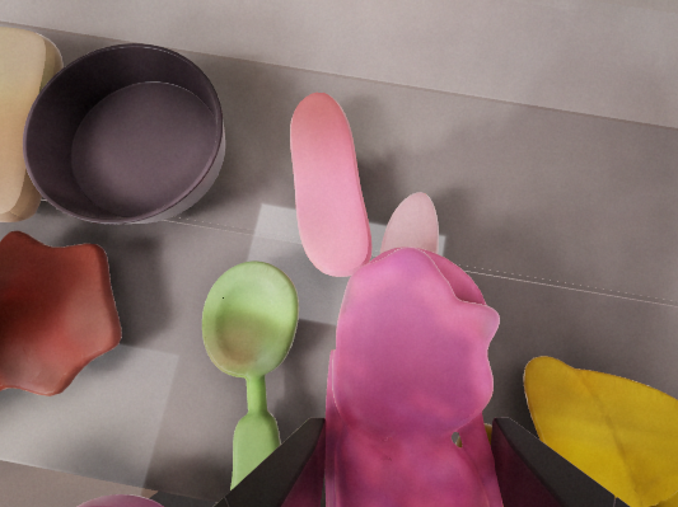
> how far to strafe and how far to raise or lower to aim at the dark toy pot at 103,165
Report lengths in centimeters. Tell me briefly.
That's 11.0 centimeters to the left and 6.8 centimeters up.
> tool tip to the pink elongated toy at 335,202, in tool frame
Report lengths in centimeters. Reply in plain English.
2.2 centimeters to the left, 5.5 centimeters up and 4.9 centimeters forward, gripper frame.
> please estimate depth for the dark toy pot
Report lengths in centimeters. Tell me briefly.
Close to 15.3 centimeters.
